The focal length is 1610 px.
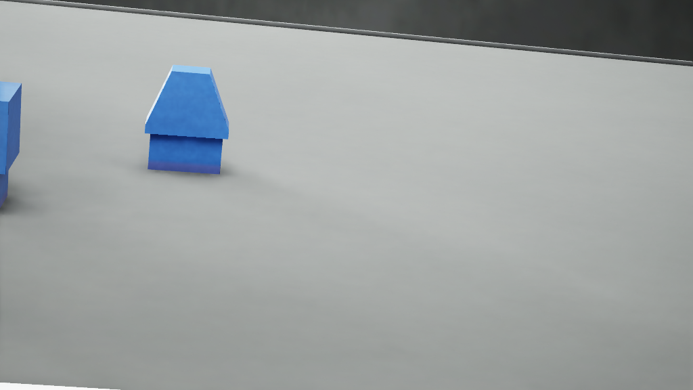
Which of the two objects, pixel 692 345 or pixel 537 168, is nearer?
pixel 692 345

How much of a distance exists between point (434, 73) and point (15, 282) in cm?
29.5

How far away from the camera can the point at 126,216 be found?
37.0cm

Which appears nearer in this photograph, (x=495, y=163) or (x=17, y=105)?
(x=17, y=105)

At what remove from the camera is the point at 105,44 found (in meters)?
0.583

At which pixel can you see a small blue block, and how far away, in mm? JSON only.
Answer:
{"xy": [174, 128], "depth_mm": 409}

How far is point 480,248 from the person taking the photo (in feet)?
1.222

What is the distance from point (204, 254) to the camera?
34.7 centimetres

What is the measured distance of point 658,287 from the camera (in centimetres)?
35.6

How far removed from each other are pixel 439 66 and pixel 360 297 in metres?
0.286

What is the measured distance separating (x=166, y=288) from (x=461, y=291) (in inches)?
2.46

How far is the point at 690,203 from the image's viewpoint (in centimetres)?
43.5

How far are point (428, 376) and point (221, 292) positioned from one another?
54 millimetres

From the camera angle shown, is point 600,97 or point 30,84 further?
point 600,97

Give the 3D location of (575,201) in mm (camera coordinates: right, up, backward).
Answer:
(60, -2, -424)

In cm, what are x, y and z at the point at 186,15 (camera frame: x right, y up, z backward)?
(-6.5, 7.3, -65.7)

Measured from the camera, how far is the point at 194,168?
414mm

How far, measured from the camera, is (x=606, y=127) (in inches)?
20.61
